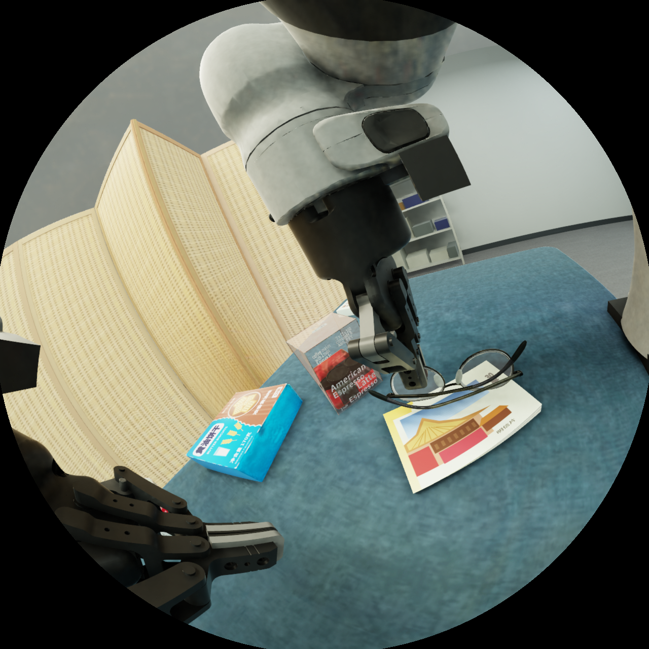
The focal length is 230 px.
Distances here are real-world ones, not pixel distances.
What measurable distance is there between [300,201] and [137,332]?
99.9 centimetres

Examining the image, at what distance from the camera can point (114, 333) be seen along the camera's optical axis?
2.091 ft

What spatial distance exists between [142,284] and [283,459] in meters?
0.792

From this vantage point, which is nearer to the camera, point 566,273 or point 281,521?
point 281,521

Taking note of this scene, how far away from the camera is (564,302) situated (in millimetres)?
214

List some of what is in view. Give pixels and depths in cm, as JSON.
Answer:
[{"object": "eyeglasses", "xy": [501, 371], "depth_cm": 13.9}]

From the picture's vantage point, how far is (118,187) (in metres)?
0.468

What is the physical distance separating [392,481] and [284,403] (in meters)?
0.201

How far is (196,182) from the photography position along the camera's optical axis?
71.5cm

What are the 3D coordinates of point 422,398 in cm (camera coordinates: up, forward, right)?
(-7.6, 21.0, 10.0)

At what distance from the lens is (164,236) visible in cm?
49.8

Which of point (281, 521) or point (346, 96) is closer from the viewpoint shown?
point (346, 96)

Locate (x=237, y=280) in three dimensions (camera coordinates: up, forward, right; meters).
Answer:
(0.169, 0.812, -0.334)

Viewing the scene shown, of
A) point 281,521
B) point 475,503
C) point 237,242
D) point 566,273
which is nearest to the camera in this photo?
point 475,503

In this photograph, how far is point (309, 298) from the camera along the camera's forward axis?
1120 mm

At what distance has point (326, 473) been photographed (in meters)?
0.211

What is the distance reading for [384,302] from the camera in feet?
0.426

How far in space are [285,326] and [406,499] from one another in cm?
101.5
